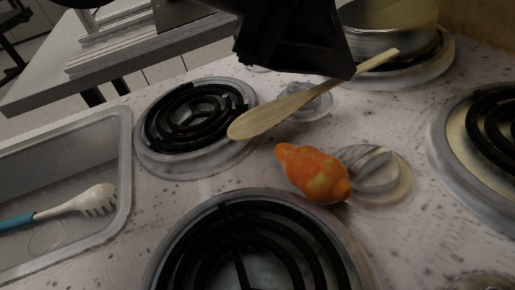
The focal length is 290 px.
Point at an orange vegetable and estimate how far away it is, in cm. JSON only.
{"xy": [310, 173], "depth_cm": 17.5}
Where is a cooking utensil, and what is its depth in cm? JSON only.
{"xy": [89, 197], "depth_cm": 31.4}
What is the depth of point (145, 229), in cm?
21.1
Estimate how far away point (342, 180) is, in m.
0.171
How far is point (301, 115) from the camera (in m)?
0.255
